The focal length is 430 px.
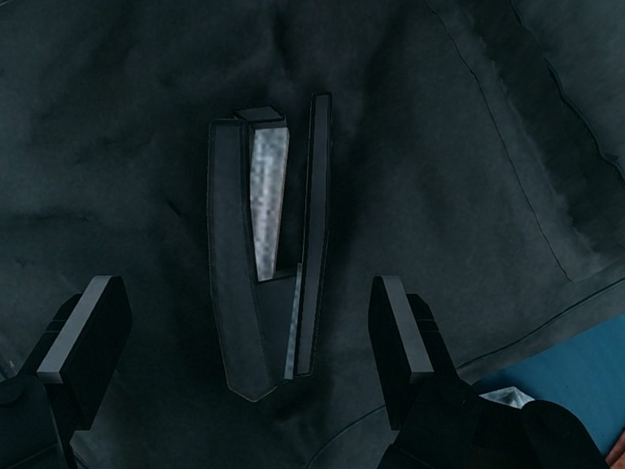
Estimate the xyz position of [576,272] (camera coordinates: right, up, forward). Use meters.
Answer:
(0.114, -0.016, 0.196)

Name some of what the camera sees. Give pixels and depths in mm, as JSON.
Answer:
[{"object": "black stapler", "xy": [261, 307], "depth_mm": 182}]

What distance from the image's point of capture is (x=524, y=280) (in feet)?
0.657

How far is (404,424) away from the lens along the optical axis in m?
0.086

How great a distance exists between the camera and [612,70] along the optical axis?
167mm

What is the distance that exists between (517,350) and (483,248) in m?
0.053

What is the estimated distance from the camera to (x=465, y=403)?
91 millimetres

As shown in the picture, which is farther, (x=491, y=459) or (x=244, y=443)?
(x=244, y=443)

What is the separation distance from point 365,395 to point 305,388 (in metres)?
0.030

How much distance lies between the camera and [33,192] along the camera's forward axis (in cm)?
19.0

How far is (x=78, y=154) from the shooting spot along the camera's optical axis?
19.3cm

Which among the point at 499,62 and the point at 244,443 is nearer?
the point at 499,62

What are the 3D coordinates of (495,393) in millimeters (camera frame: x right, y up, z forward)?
(99, -86, 241)

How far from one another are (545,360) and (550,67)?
0.531ft

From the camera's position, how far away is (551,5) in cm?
16.8

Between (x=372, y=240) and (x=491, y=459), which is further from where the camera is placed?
(x=372, y=240)

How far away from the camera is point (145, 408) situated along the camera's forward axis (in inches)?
7.05

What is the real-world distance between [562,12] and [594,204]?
0.078 meters
